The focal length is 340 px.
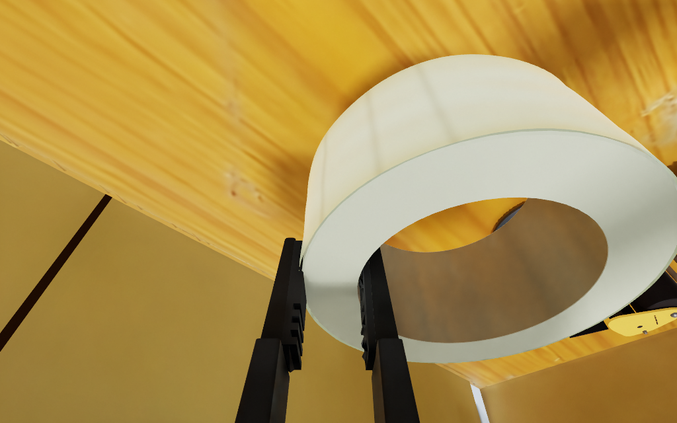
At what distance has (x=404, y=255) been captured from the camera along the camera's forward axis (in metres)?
0.166

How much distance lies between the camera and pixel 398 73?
0.109m

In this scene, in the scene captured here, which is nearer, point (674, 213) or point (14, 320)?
point (674, 213)

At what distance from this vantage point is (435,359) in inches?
5.68

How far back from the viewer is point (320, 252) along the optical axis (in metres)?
0.097

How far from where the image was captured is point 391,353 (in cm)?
8.0

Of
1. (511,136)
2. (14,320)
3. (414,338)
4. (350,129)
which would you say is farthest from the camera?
(14,320)

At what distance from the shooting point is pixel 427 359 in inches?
5.68

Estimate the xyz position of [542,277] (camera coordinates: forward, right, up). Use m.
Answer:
(0.130, 0.079, -0.026)

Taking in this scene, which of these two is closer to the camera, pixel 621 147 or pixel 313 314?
pixel 621 147

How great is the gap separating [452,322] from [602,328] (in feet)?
0.833

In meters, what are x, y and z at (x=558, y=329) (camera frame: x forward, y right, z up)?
(0.127, 0.083, -0.045)

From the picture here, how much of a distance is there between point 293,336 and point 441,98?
0.247 feet

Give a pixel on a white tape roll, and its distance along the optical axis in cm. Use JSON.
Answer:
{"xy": [420, 149], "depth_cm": 7.6}

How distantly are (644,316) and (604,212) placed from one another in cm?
27.7

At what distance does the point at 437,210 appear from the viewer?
0.086 metres

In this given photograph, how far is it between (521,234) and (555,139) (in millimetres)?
85

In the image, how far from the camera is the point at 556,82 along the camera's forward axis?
9.7 centimetres
